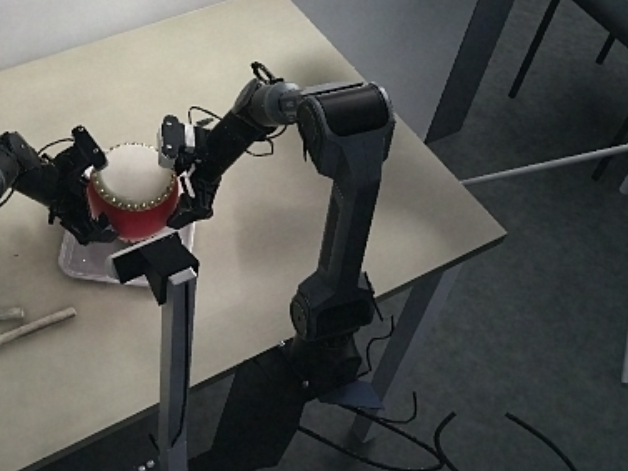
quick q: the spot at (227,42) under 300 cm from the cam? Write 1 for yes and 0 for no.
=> 1
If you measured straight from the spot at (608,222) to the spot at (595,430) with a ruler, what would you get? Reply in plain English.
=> Looks like 64 cm.
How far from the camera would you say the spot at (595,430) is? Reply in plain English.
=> It's 234 cm away.
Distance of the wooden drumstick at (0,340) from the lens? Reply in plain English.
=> The camera is 134 cm from the wooden drumstick at (0,340).
